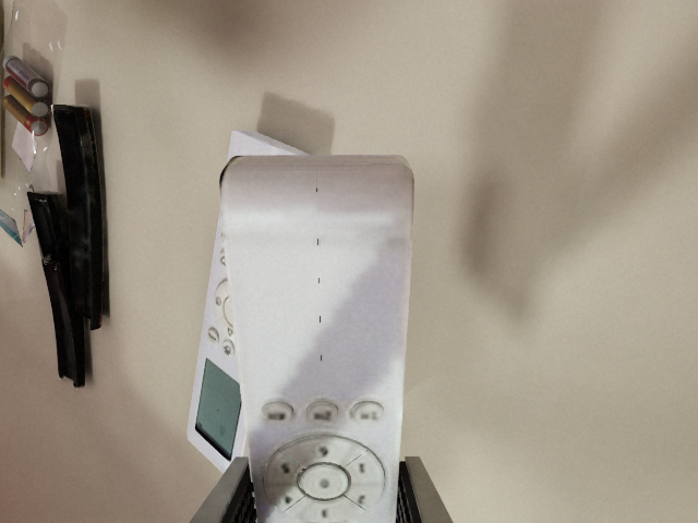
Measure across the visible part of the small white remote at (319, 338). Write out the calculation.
True size ~ 4.0 cm
Edges: (234, 338), (406, 338)
Size in the image = 406 - 234 = 172 px
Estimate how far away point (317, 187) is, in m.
0.114
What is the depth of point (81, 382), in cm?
43.1
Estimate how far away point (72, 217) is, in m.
0.400
